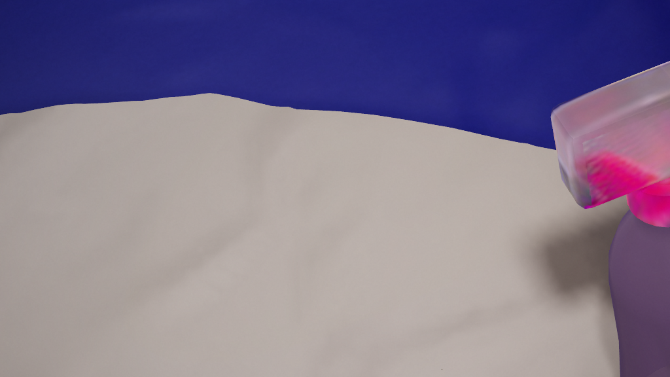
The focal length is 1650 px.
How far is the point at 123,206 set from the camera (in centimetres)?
78.8

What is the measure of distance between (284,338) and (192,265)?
0.062 m

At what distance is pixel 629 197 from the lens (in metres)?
0.557

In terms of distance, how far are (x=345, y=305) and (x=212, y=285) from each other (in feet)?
0.212

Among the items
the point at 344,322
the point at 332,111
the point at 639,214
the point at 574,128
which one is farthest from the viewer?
the point at 332,111

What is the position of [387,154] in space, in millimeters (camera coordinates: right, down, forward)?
(25, -16, 771)

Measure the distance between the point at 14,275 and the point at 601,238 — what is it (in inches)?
10.68

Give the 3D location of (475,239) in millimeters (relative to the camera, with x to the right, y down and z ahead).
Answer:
(62, 22, 730)

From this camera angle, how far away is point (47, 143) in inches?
32.32

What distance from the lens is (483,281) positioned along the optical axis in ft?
2.342

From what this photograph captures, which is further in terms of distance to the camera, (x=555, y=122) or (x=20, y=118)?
(x=20, y=118)

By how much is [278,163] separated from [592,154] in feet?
0.909

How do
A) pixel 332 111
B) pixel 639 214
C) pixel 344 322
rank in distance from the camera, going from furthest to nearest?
pixel 332 111 → pixel 344 322 → pixel 639 214

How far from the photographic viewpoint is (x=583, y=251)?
2.338ft

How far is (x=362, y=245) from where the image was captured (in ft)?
2.416

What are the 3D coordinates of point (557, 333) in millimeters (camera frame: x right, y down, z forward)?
(93, 60, 688)

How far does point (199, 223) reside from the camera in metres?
0.770

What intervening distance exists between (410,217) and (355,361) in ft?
0.265

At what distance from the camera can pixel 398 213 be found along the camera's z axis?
0.747m

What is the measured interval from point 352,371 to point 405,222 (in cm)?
8.2

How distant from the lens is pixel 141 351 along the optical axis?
2.374 ft

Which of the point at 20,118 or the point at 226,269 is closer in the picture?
the point at 226,269
